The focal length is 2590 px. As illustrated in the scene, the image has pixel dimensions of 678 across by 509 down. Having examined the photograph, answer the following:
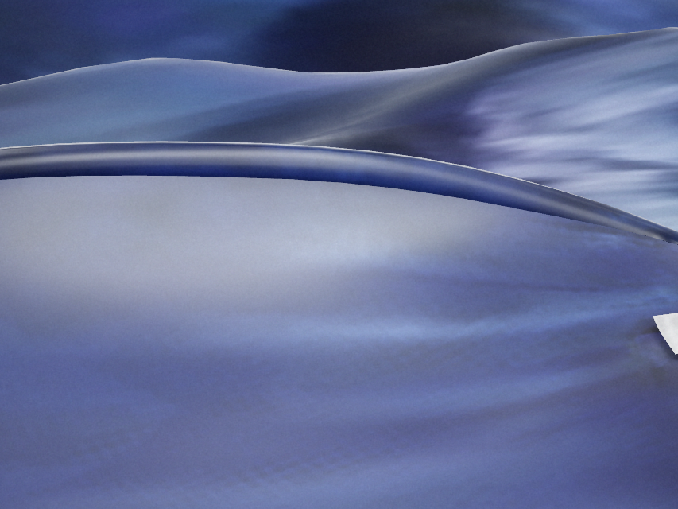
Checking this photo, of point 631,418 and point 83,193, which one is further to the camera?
point 83,193

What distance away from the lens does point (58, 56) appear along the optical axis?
4.545 feet

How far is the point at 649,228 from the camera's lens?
2.697ft

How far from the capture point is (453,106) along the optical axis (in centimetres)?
100.7

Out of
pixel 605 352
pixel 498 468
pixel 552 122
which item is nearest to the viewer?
pixel 498 468

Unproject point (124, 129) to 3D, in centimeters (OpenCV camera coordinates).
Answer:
(-8.7, -5.1, 105.5)

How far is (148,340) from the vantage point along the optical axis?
77.0 cm

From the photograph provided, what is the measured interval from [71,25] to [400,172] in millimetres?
641

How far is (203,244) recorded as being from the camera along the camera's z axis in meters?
0.79

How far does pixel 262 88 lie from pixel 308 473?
382 millimetres

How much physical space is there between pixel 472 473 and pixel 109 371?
4.74 inches

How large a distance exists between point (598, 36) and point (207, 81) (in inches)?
6.50

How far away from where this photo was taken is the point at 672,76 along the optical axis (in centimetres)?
100.3

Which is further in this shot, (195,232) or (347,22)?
(347,22)

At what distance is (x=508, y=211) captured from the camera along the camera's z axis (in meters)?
0.81

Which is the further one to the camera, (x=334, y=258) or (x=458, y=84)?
(x=458, y=84)

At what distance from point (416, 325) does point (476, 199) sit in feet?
0.18

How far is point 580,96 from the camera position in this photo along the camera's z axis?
3.294 ft

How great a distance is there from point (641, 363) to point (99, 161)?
17.6 centimetres

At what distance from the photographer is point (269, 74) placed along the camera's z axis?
108.6 cm

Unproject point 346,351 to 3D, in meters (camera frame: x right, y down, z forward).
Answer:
(0.002, 0.029, 0.769)

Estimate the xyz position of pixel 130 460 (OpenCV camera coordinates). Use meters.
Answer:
(-0.058, 0.058, 0.723)

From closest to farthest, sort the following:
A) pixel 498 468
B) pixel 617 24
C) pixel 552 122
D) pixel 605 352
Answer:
pixel 498 468 → pixel 605 352 → pixel 552 122 → pixel 617 24
